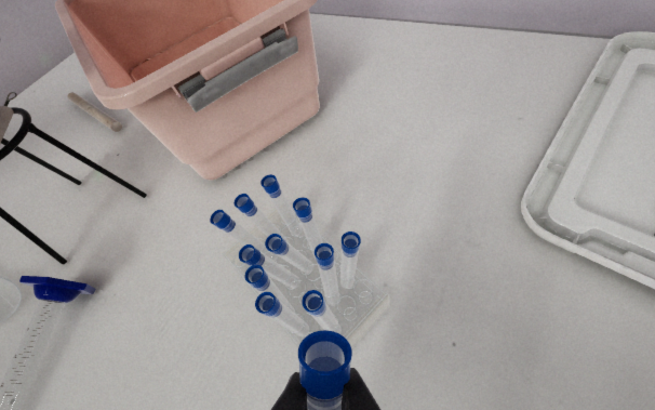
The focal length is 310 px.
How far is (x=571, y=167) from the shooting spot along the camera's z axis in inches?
11.28

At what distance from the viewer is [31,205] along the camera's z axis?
0.41m

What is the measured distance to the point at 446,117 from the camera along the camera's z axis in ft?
1.18

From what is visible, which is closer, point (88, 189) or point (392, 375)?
point (392, 375)

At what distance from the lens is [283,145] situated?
38.3cm

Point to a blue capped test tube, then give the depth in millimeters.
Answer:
[249,238], 262 millimeters

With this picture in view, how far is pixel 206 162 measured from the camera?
339 mm

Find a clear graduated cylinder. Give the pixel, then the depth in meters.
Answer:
(47, 292), 0.282 meters

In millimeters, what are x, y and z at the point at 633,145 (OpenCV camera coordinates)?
(288, -56, 297)

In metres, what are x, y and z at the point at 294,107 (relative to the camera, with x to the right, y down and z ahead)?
(-0.038, -0.113, 0.363)

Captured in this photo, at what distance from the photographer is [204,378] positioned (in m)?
0.26

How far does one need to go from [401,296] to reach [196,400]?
7.23 inches

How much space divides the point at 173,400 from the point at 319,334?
0.803 ft

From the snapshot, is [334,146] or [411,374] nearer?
[411,374]

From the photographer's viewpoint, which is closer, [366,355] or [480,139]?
[366,355]

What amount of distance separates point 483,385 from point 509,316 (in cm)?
5.5

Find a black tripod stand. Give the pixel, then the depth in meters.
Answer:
(26, 124), 0.274 meters

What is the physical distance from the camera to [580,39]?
389 millimetres

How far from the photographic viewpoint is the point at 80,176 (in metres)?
0.42

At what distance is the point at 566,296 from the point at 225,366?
10.83 inches
